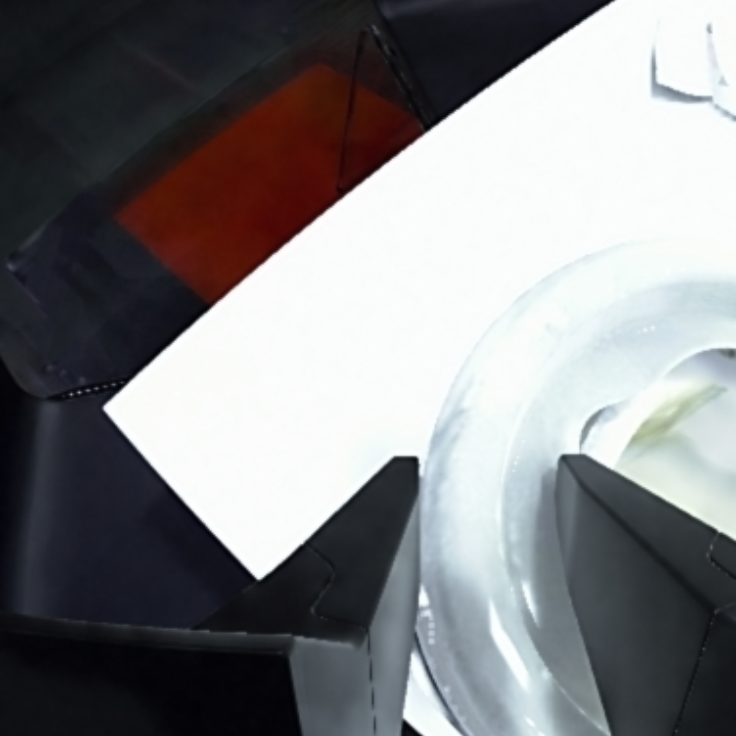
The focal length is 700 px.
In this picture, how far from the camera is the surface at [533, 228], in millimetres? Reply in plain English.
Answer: The depth of the surface at [533, 228] is 434 mm.
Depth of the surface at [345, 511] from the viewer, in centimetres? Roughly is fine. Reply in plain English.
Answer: In camera coordinates, the surface at [345, 511] has a depth of 8 cm.
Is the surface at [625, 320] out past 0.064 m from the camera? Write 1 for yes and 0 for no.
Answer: 1
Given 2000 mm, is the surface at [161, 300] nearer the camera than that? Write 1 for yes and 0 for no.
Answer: 1
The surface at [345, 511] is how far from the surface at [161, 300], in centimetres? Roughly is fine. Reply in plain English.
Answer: Going straight from the surface at [161, 300] to the surface at [345, 511] covers 129 cm.
